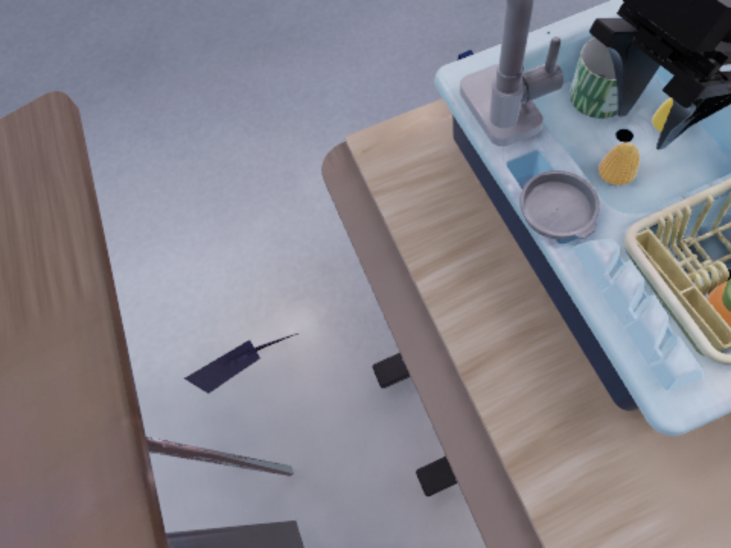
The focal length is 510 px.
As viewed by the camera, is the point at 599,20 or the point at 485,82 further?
the point at 485,82

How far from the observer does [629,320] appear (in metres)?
0.374

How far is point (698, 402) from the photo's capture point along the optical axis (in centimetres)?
35.0

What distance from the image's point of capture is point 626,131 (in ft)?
1.791

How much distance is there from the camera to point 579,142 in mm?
519

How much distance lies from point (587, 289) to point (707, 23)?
0.201 metres

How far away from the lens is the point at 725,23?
263mm

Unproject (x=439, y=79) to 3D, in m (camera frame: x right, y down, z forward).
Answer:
(0.077, -0.195, 0.510)

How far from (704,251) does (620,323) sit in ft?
0.450

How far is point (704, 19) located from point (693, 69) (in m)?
0.065

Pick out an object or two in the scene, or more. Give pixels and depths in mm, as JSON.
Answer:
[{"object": "gray faucet spout", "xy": [521, 20], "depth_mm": 361}, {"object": "yellow rounded toy", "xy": [628, 154], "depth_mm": 464}, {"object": "gray faucet knob", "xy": [536, 87], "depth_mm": 430}, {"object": "yellow dish rack", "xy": [687, 297], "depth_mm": 398}]

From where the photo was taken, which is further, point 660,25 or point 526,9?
point 526,9

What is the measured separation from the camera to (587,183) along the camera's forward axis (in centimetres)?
42.2

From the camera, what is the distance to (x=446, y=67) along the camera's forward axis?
515 millimetres

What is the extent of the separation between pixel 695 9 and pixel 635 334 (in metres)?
0.218

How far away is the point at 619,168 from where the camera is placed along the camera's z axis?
1.553 ft

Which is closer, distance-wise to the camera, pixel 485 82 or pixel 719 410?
pixel 719 410

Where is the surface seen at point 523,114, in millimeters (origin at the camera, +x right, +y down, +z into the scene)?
(148, -147, 464)
